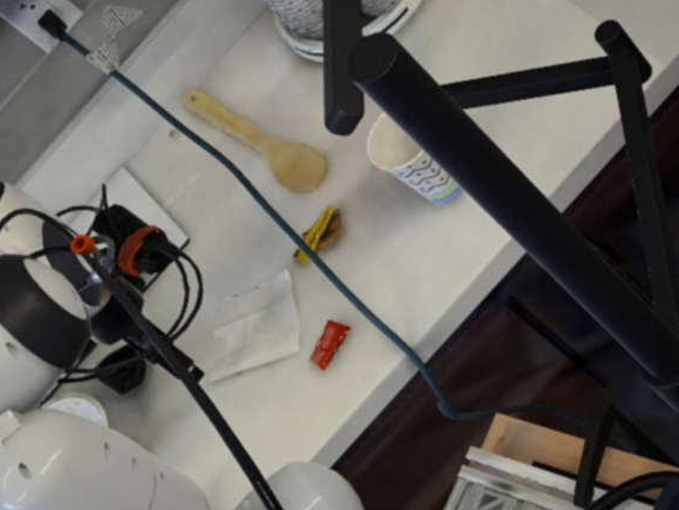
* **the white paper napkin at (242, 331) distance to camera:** 6.7 feet
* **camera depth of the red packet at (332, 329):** 6.4 feet
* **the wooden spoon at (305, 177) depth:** 6.9 feet
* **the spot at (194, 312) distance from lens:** 5.7 feet
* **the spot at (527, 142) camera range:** 6.4 feet
